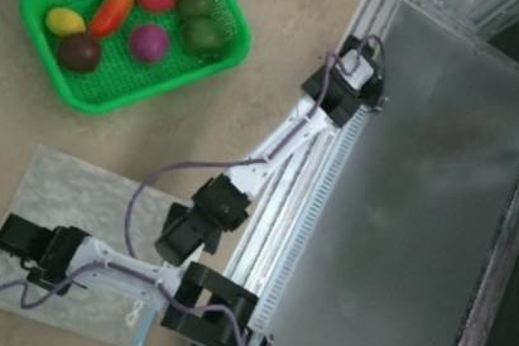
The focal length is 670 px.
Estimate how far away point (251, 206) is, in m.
1.340
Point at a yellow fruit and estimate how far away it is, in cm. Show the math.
Location: (54, 19)
Endpoints: (46, 24), (80, 17)
Size in the image = √((80 − 46)² + (24 − 17)²) = 35 px
Actual size ≈ 6.2 cm
Depth = focal length × actual size / size in the image = 670 × 6.2 / 35 = 118.7 cm
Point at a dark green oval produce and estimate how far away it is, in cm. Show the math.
Location: (202, 37)
Endpoints: (180, 36), (225, 36)
Size in the image = 225 − 180 = 45 px
Actual size ≈ 8.7 cm
Depth = focal length × actual size / size in the image = 670 × 8.7 / 45 = 129.5 cm
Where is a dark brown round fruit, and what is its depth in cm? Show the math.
Location: (80, 46)
Endpoints: (55, 53), (101, 53)
Size in the image = 101 − 55 = 46 px
Actual size ≈ 7.9 cm
Depth = focal length × actual size / size in the image = 670 × 7.9 / 46 = 115.1 cm
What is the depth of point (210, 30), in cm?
130.1
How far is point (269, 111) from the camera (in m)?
1.388
